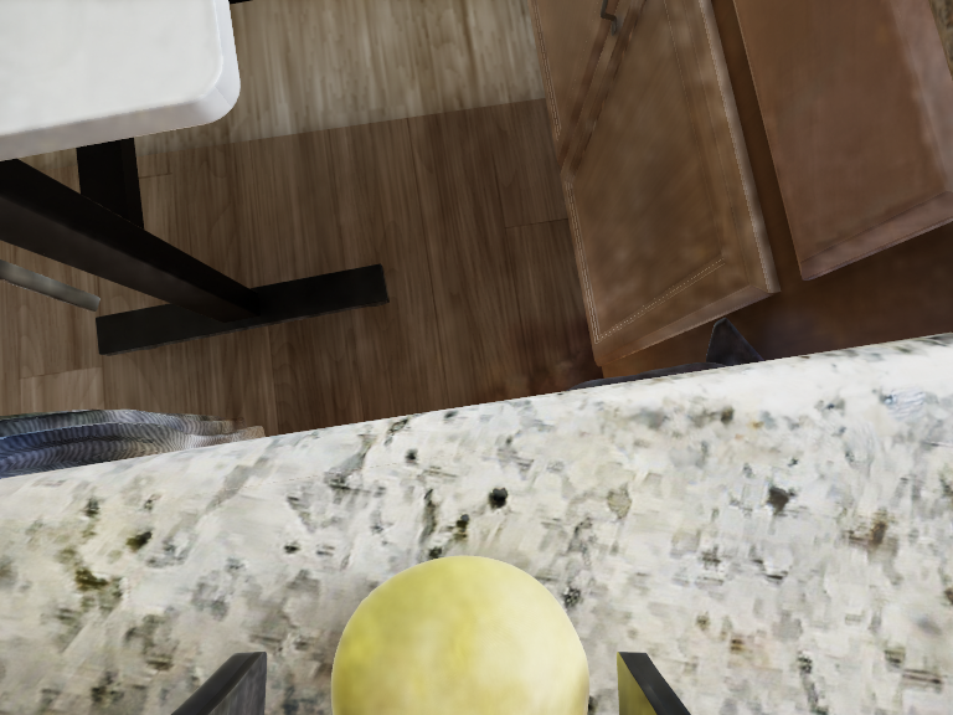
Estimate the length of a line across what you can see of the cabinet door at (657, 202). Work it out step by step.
Actual size: about 40.7 cm
Endpoints: (613, 14), (688, 329)
Apparent size = sqrt((688 - 613)^2 + (329 - 14)^2) = 324 px
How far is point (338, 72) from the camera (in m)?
1.176
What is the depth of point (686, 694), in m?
0.153
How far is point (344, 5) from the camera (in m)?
1.199
